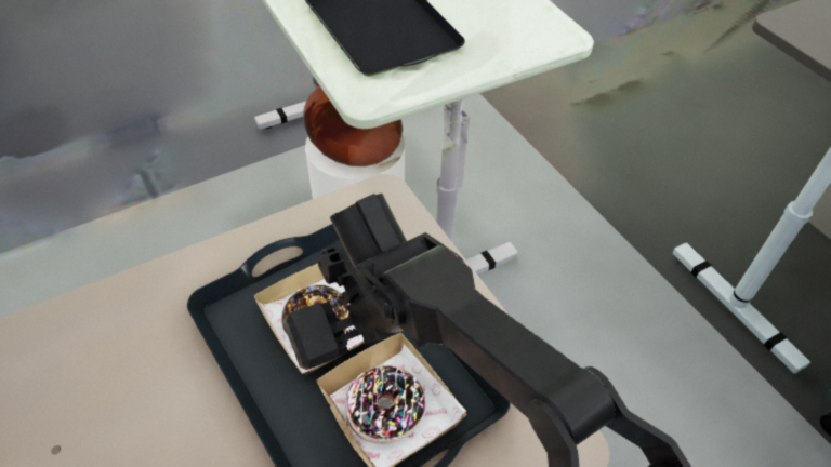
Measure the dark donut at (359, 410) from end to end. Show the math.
True size ≈ 9.9 cm
Edges: (356, 433), (413, 376)
Apparent size = √((413 - 356)² + (433 - 376)²) = 81 px
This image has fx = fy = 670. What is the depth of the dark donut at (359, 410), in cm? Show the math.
Distance from the camera = focal length × true size / apparent size = 670 × 9.9 / 81 = 81.9 cm
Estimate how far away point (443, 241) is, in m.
1.037
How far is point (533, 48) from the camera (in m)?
1.451
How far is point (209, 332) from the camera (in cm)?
91.1
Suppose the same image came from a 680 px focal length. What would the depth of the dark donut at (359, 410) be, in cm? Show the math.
Distance from the camera = focal length × true size / apparent size = 680 × 9.9 / 81 = 83.1 cm
